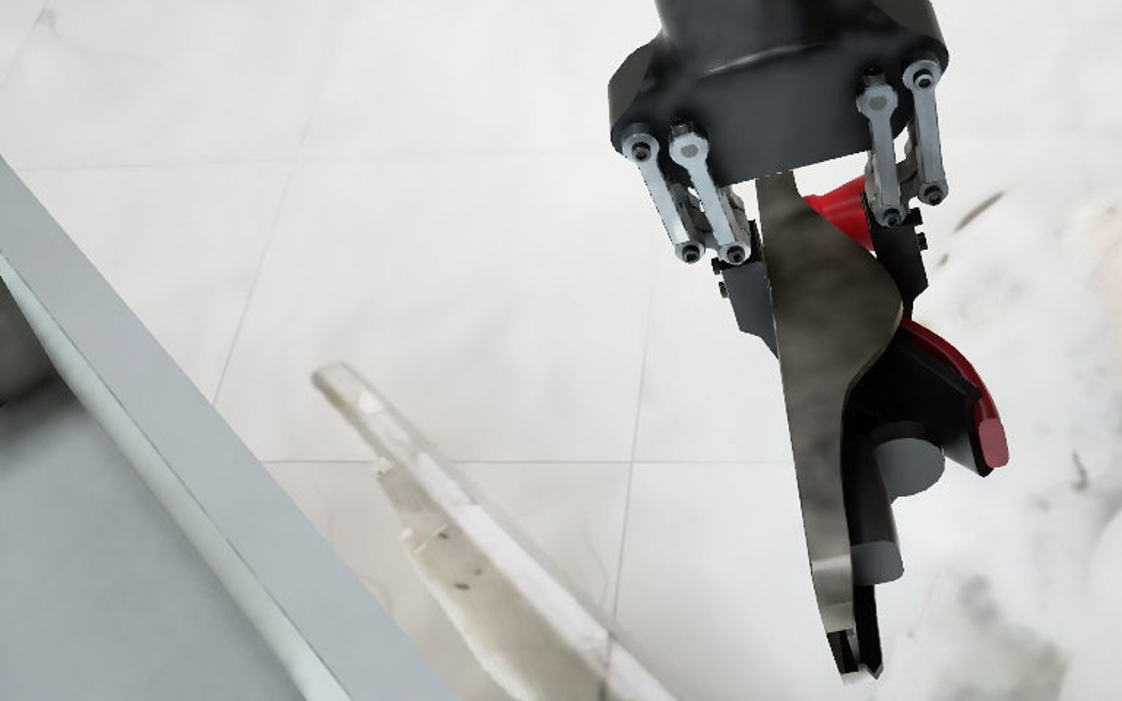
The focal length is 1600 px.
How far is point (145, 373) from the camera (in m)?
0.416
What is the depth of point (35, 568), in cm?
49.3
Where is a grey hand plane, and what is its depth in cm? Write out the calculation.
Position in the image: (861, 358)
Edges: (789, 432), (993, 401)
Size in pixels = sqrt((993 - 789)^2 + (432 - 401)^2) = 206 px
Actual size: about 5.8 cm
Depth = focal length * actual size / size in pixels = 1600 * 5.8 / 206 = 45.0 cm
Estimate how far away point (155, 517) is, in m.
0.499
